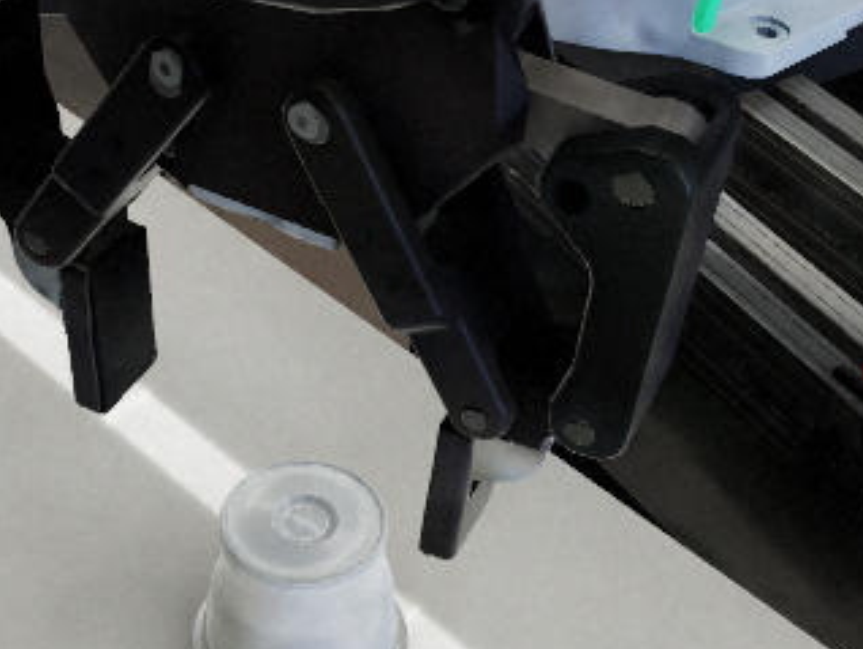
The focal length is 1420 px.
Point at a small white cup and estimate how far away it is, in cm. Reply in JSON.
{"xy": [316, 525], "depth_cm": 31.0}
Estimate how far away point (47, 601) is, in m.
0.351
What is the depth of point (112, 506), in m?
0.374
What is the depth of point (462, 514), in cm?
26.7
